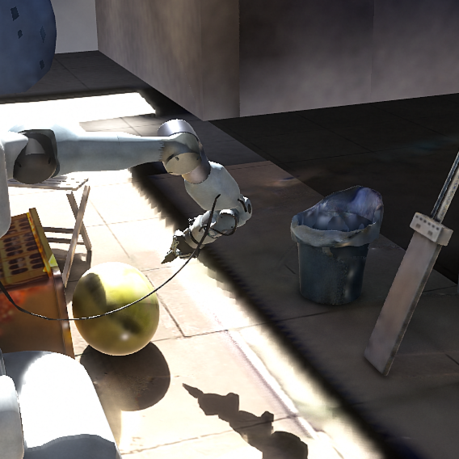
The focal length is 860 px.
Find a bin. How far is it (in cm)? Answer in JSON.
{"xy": [327, 242], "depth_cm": 264.2}
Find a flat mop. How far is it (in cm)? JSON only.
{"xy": [395, 305], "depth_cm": 233.4}
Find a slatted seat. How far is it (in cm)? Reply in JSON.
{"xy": [69, 187], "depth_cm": 296.7}
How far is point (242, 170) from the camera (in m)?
4.113
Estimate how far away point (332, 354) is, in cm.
244.2
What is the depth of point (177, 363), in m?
2.421
